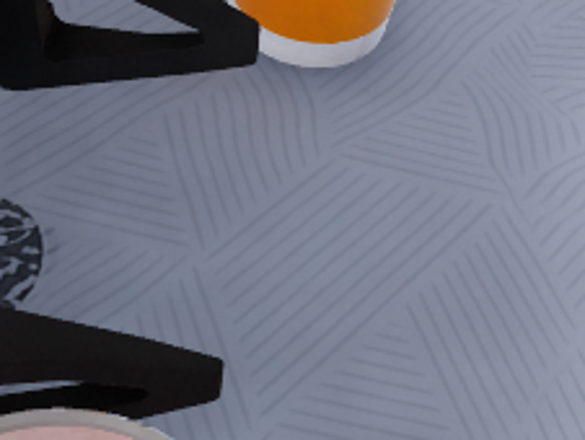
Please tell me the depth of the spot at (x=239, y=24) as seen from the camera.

0.258 m.

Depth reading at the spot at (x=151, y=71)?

0.276 m.

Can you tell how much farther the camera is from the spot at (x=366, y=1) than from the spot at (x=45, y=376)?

0.136 m.

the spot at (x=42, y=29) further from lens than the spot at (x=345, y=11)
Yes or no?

No.

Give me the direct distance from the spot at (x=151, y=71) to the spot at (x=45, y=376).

0.113 m.

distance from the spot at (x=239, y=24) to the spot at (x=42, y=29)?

0.057 m.

